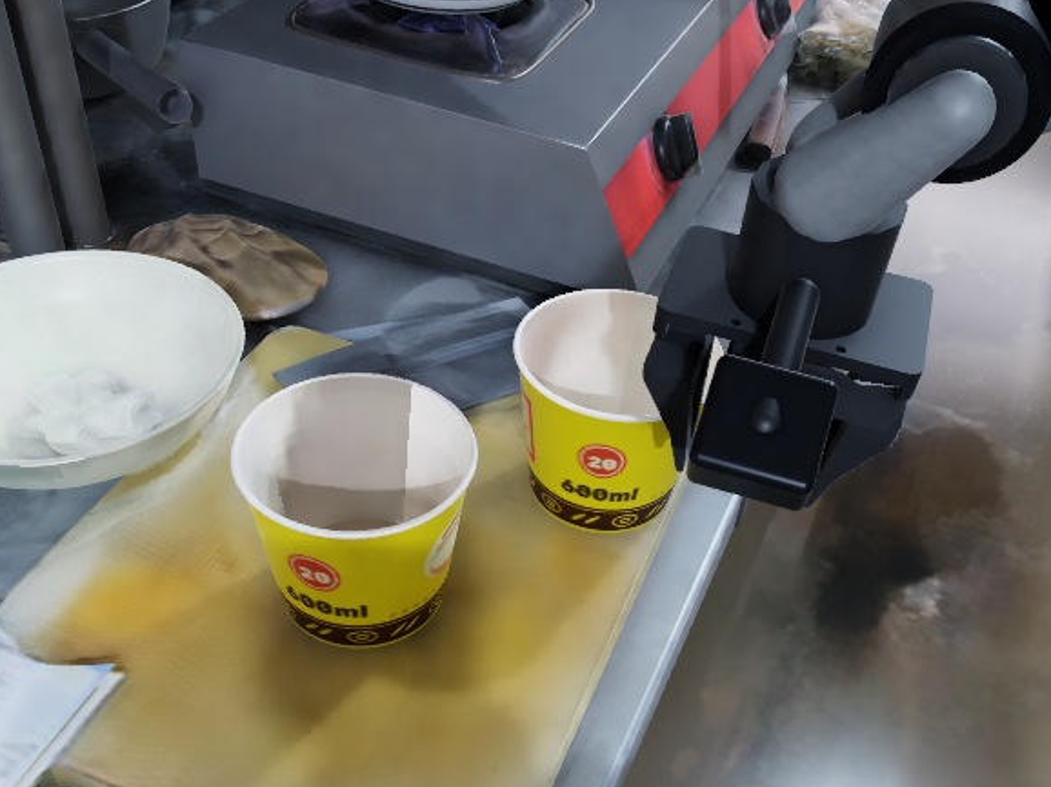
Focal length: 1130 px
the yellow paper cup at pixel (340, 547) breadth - 4.2 inches
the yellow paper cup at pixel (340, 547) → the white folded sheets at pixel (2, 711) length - 7.1 inches
